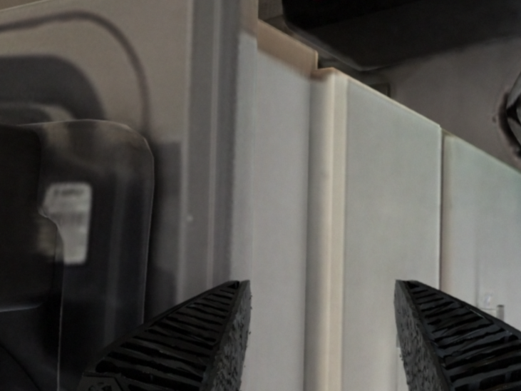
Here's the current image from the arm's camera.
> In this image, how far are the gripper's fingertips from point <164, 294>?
61 mm
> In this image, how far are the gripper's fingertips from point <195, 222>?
52 mm
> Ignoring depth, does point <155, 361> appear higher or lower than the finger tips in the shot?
lower
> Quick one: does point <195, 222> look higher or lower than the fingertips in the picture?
higher
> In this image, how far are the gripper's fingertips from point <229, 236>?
46 mm
